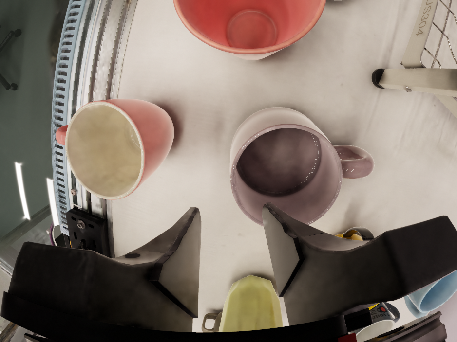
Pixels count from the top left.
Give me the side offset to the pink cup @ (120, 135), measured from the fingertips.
12.2 centimetres to the left
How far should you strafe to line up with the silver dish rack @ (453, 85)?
15.8 centimetres to the right
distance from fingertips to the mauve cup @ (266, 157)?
12.4 centimetres
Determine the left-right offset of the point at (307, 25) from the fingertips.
4.5 centimetres to the right
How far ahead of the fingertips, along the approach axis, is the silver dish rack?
2.2 centimetres
